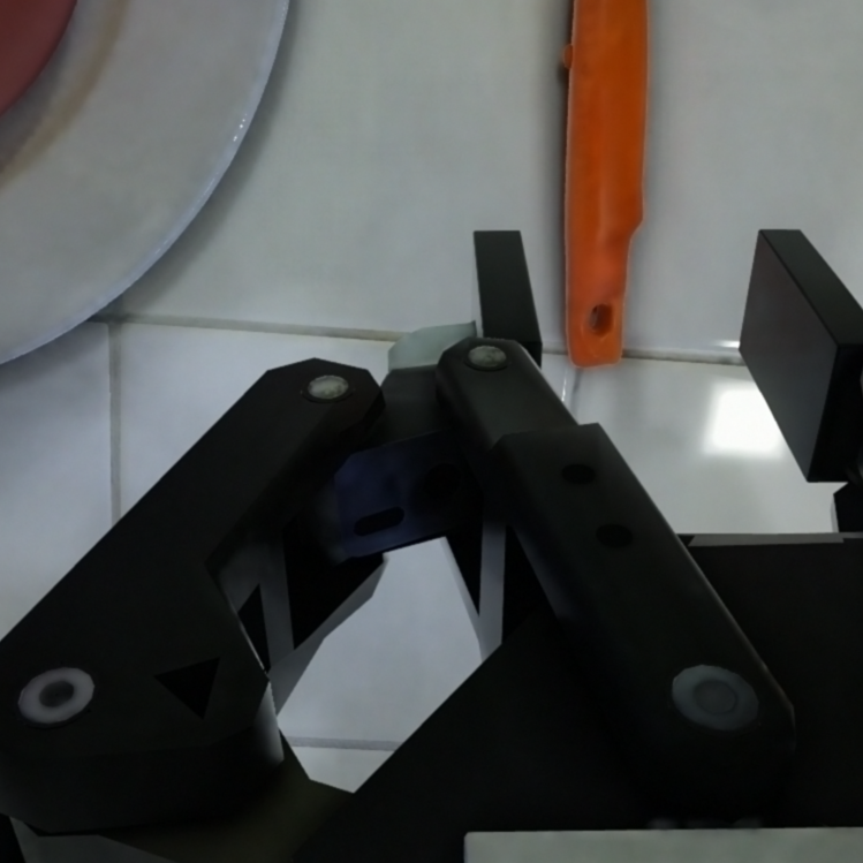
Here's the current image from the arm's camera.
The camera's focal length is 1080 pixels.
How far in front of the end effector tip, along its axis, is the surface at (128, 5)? 81 mm
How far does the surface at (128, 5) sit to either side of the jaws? 93 mm left
